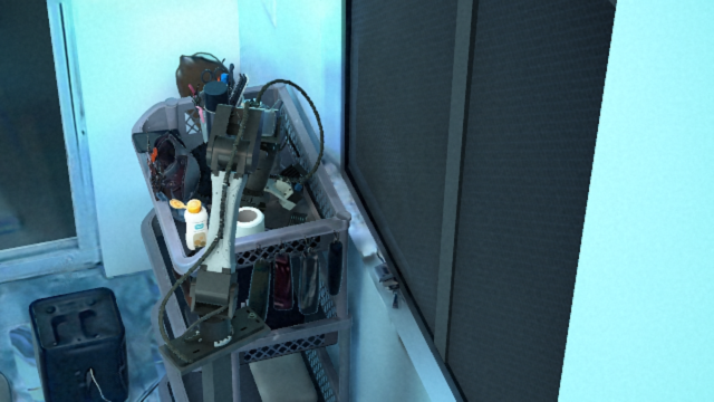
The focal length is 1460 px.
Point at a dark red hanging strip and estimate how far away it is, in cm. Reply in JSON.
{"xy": [286, 283], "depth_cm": 305.0}
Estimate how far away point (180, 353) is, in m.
2.787
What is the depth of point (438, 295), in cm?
280.9
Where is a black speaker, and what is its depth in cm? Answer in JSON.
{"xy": [96, 367], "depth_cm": 382.3}
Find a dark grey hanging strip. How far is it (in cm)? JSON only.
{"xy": [309, 276], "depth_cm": 306.0}
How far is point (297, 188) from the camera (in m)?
3.169
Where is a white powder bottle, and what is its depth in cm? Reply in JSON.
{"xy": [194, 222], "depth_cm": 308.4}
